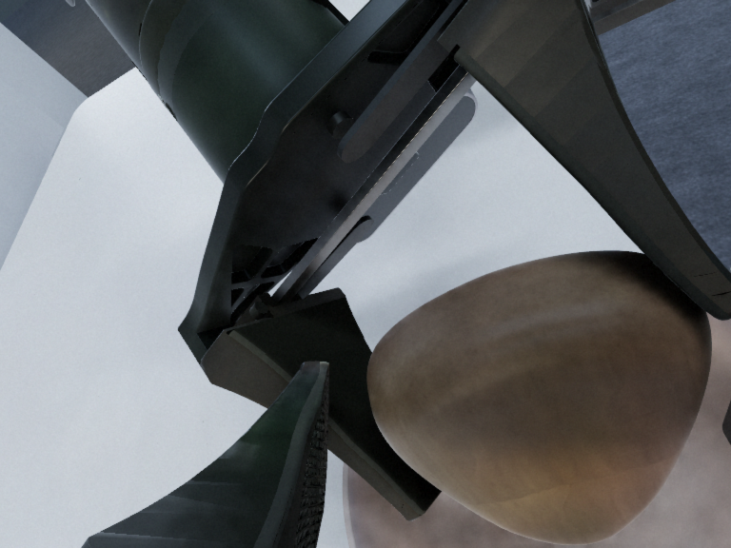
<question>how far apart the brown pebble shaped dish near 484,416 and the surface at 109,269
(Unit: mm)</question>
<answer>Roughly 491 millimeters.</answer>
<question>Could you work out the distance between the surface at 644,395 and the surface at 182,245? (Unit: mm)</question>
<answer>Roughly 425 millimeters.</answer>
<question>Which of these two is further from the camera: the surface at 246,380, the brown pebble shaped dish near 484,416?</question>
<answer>The surface at 246,380.</answer>
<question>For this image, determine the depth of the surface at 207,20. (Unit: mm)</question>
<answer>Roughly 123 millimeters.</answer>
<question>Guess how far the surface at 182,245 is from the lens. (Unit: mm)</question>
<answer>Roughly 455 millimeters.</answer>
